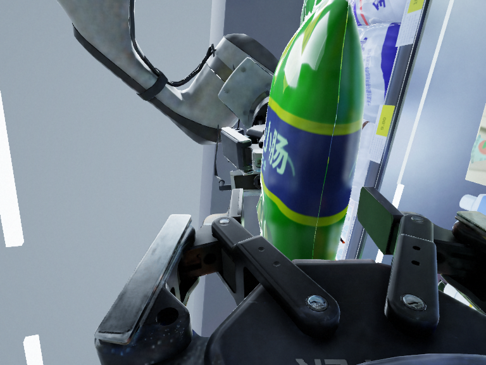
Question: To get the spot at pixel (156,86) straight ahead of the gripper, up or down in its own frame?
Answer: up

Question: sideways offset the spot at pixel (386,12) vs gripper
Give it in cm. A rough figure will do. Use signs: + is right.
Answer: 19

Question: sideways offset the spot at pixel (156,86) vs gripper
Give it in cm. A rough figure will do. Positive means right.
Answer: -16

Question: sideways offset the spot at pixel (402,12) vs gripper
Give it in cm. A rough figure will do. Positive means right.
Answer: 21

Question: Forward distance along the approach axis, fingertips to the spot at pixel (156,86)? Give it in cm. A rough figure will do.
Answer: 24

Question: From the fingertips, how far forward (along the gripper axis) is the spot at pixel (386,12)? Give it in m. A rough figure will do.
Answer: 0.37

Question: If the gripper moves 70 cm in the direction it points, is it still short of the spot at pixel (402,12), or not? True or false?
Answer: false

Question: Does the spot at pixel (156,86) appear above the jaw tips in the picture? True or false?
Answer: true

